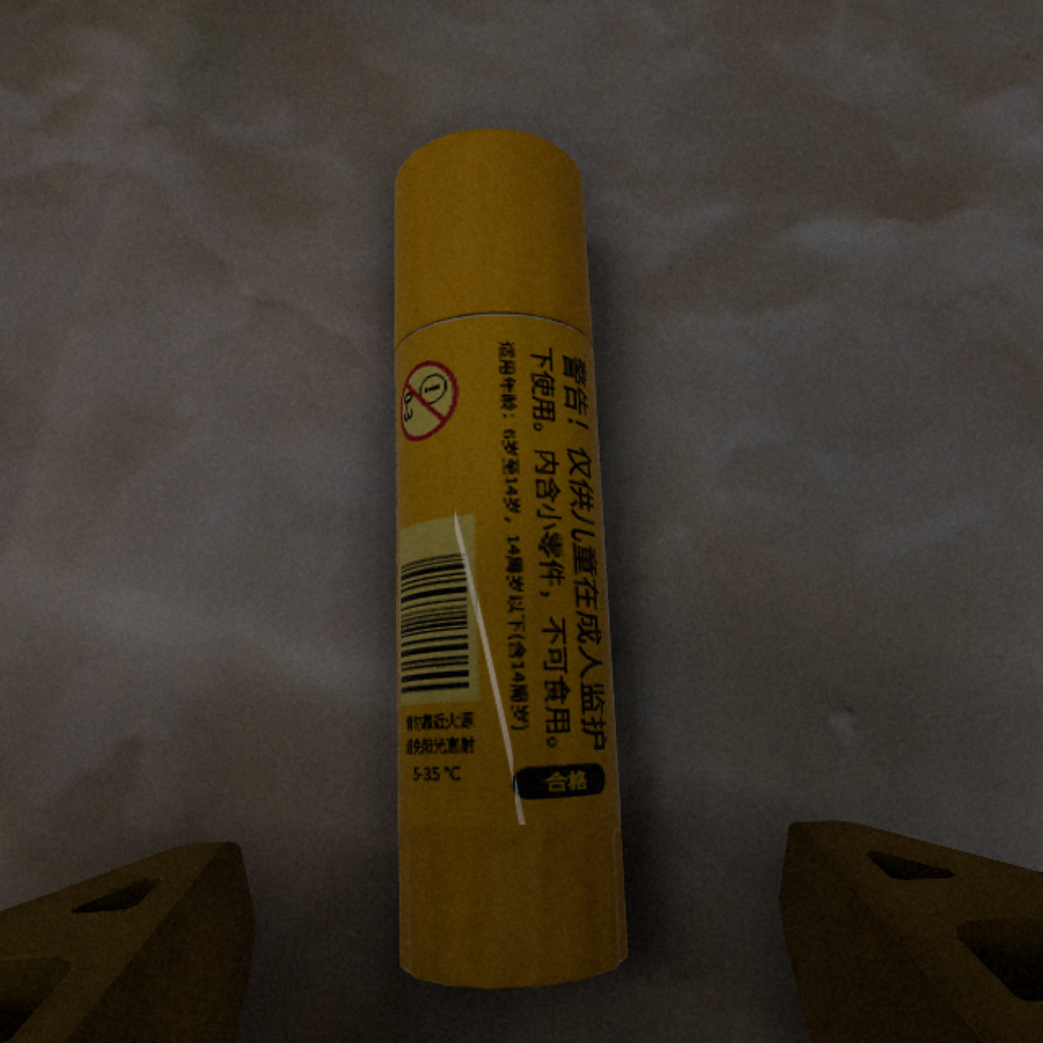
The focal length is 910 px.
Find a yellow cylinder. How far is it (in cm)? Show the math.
Location: (497, 246)
Opposite edges: (394, 243), (586, 235)
Span in pixels = sqrt((586 - 394)^2 + (243 - 235)^2) = 192 px
Physical span ≈ 2.4 cm
Depth = focal length * physical span / span in pixels = 910 * 2.4 / 192 = 11.4 cm
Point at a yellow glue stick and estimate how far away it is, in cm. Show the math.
Location: (497, 825)
Opposite edges: (505, 314), (513, 987)
Span in pixels = sqrt((513 - 505)^2 + (987 - 314)^2) = 673 px
Physical span ≈ 7.1 cm
Depth = focal length * physical span / span in pixels = 910 * 7.1 / 673 = 9.6 cm
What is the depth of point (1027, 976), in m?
0.071
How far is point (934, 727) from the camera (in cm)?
11.9
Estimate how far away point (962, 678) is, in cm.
12.0
